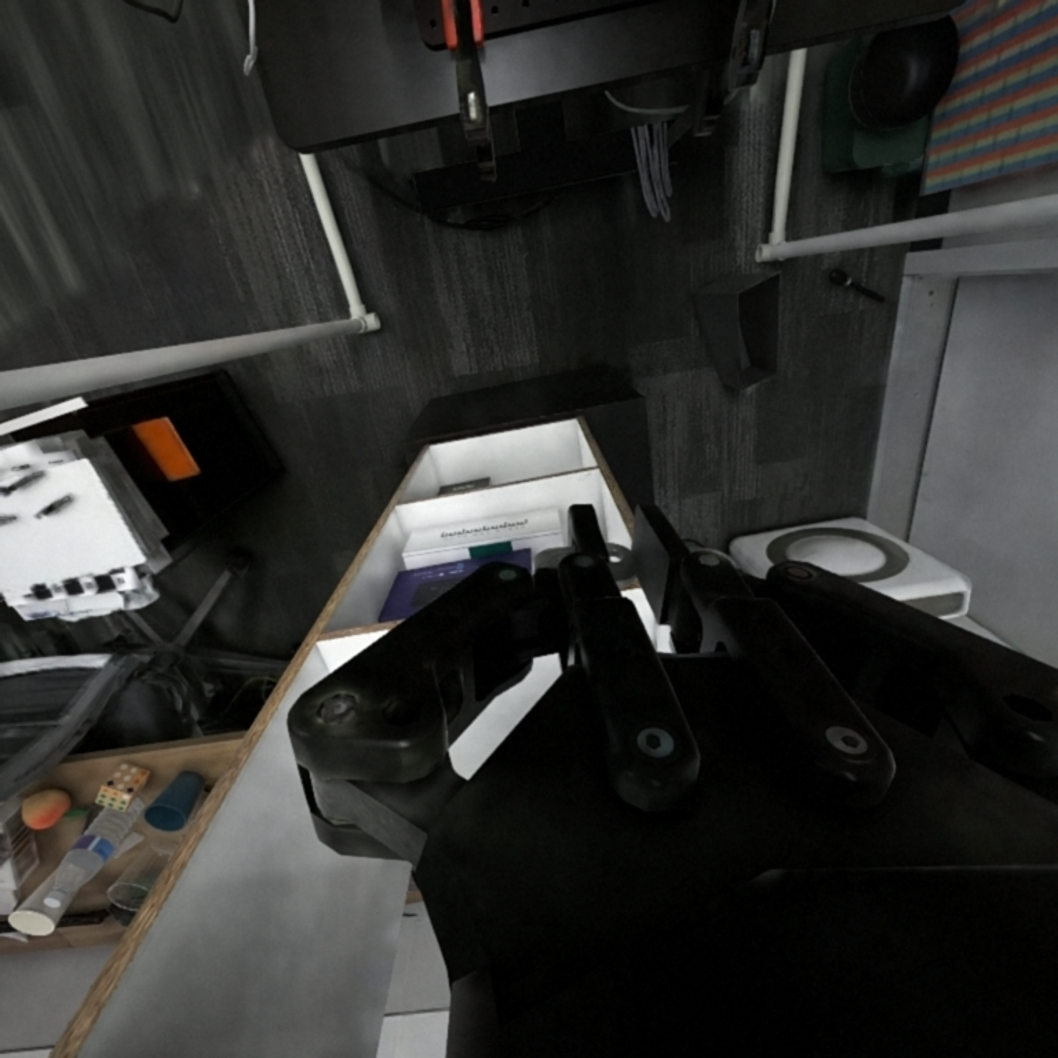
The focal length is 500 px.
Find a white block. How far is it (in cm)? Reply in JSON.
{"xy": [84, 507], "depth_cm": 85.3}
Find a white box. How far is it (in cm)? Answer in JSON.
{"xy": [543, 528], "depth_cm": 65.1}
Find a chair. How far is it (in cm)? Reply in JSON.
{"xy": [44, 689], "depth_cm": 114.9}
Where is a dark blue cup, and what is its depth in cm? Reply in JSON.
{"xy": [179, 807], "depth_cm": 95.5}
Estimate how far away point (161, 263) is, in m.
1.267
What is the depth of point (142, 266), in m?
1.269
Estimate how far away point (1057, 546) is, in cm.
114.3
